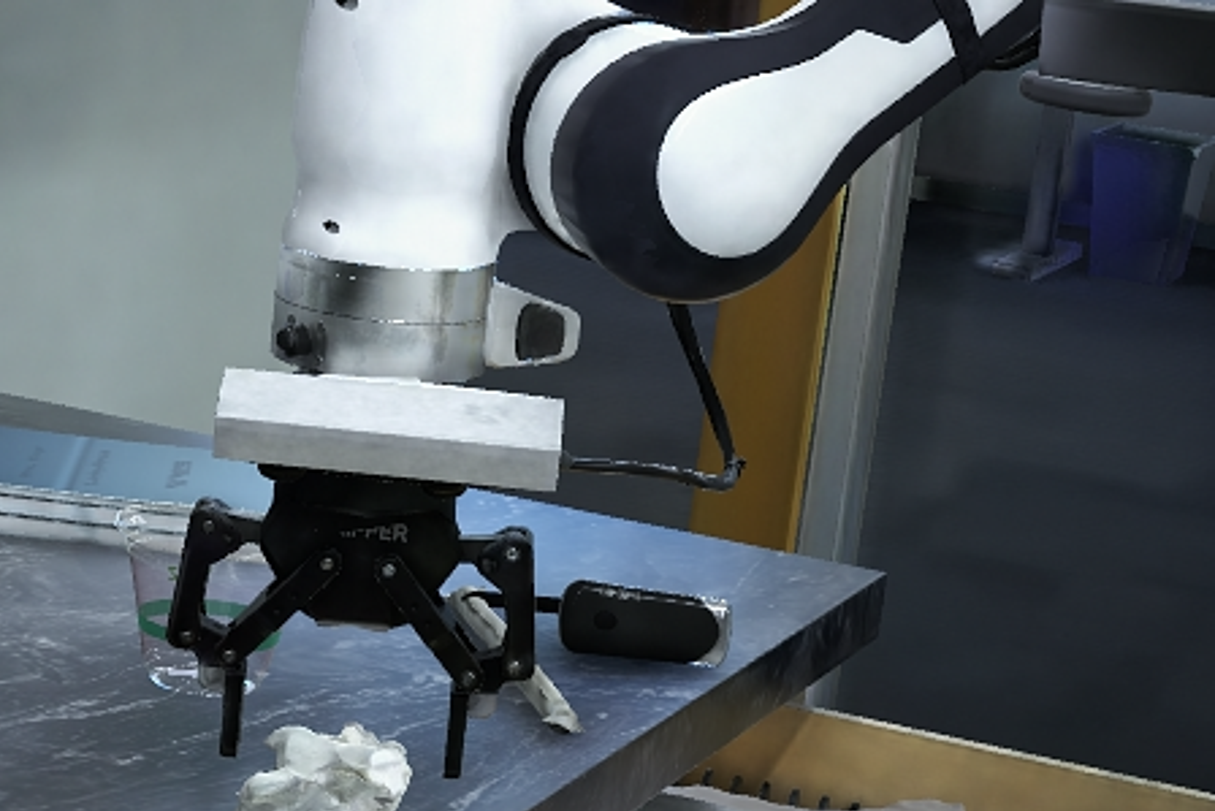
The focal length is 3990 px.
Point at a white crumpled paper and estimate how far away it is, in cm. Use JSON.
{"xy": [307, 796], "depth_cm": 160.8}
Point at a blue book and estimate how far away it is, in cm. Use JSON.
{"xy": [42, 511], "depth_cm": 210.1}
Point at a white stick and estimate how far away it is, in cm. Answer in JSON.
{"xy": [535, 690], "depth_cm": 188.7}
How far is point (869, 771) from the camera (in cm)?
221.3
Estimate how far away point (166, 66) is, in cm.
270.6
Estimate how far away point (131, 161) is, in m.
2.68
